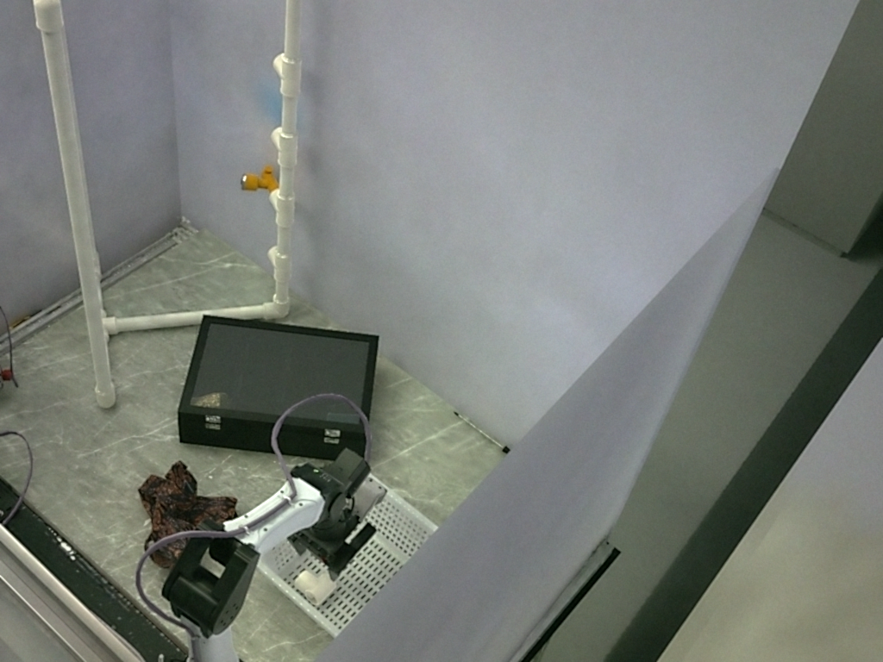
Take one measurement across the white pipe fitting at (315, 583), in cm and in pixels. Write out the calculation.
Physical size ≈ 5.9 cm
Edge pixels: (303, 571), (327, 595)
Size in pixels = sqrt((327 - 303)^2 + (595 - 571)^2) = 34 px
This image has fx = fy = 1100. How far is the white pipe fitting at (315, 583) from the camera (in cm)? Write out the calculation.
Depth = focal length * physical size / size in pixels = 1100 * 5.9 / 34 = 190.9 cm
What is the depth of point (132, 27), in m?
2.062
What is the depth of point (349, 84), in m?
1.892
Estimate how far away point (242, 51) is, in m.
2.035
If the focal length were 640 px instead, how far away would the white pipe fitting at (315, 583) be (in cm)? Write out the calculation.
Depth = focal length * physical size / size in pixels = 640 * 5.9 / 34 = 111.1 cm
